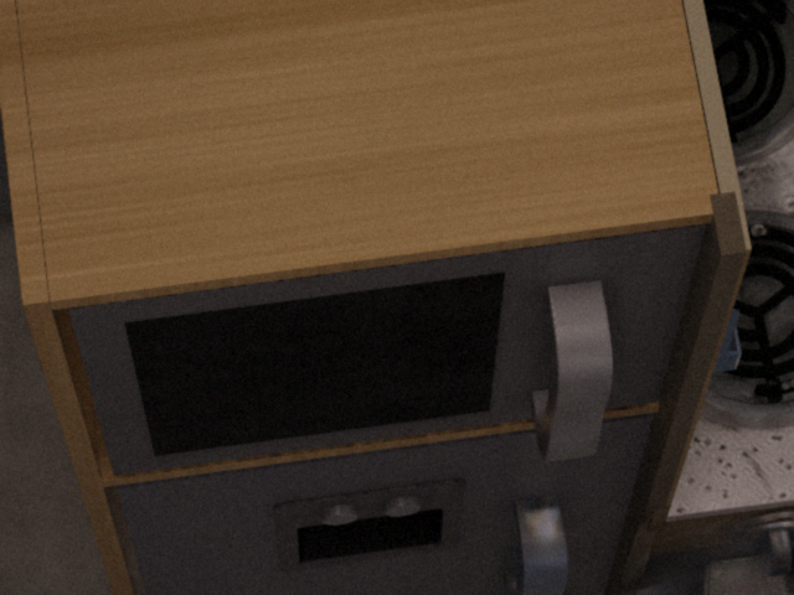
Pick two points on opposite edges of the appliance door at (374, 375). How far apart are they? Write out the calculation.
True size ≈ 28.6 cm
Endpoints: (96, 412), (676, 336)
Apparent size = sqrt((676 - 96)^2 + (412 - 336)^2) = 585 px
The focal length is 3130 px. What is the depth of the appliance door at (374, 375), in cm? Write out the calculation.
Distance from the camera = focal length * true size / apparent size = 3130 * 28.6 / 585 = 153.0 cm
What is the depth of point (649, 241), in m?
1.404
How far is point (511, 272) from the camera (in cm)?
141.7
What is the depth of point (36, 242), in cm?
137.6
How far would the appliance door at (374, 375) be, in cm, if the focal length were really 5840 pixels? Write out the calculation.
Distance from the camera = focal length * true size / apparent size = 5840 * 28.6 / 585 = 285.5 cm
